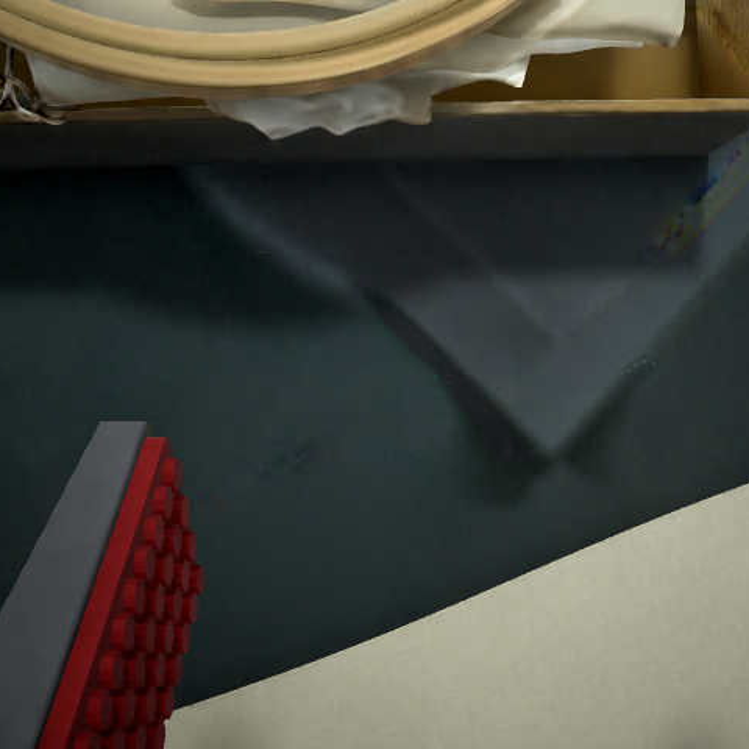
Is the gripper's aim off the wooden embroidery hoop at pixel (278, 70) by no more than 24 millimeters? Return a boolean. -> false
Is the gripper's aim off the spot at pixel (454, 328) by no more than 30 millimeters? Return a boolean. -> false
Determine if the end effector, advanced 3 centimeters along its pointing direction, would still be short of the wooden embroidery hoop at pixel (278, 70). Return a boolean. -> true
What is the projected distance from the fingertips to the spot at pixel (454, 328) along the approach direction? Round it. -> approximately 0.10 meters
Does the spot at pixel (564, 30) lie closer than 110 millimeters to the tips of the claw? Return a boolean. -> true
